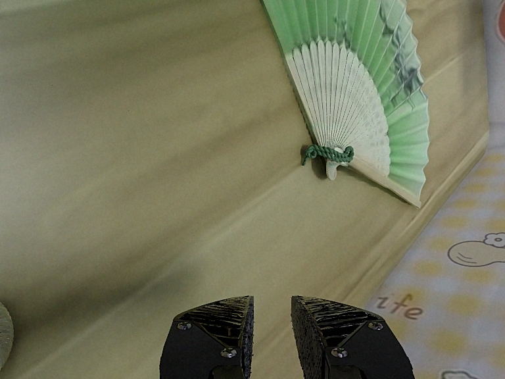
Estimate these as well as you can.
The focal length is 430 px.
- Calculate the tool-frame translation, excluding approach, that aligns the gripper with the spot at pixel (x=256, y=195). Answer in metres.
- It's 0.007 metres to the left and 0.041 metres up in the gripper's frame.
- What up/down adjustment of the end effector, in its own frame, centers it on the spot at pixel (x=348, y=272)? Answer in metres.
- Go 0.036 metres down.
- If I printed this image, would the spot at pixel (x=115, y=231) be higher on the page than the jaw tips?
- Yes.
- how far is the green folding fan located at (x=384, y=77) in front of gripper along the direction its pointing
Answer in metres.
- About 0.196 metres, forward only.
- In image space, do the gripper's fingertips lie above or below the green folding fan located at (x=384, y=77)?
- In the image, the gripper's fingertips are below the green folding fan located at (x=384, y=77).
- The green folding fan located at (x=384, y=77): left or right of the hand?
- Pretty sure it's right.
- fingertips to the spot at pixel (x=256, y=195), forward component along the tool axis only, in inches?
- About 3.4 inches.
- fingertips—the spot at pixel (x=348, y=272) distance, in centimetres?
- About 18.9 centimetres.
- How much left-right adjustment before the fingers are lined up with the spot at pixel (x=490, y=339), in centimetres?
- It comes to 17.4 centimetres to the right.
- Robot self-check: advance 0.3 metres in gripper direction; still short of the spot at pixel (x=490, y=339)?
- no
